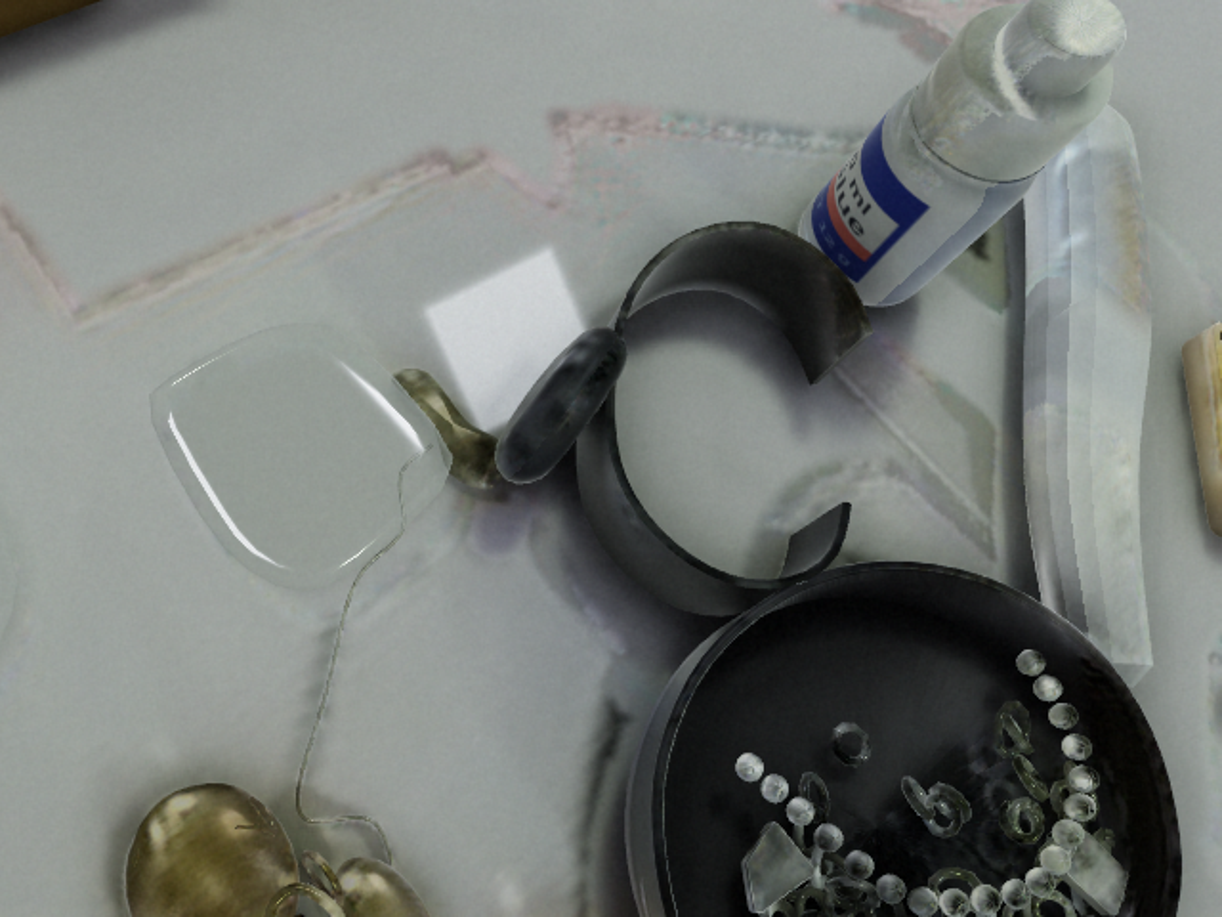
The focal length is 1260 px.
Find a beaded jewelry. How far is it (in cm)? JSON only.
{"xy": [1091, 866], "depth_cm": 21.1}
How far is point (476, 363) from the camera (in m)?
0.242
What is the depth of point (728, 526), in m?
0.240
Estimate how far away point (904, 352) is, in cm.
25.6
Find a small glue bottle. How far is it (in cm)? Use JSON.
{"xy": [877, 205], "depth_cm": 23.0}
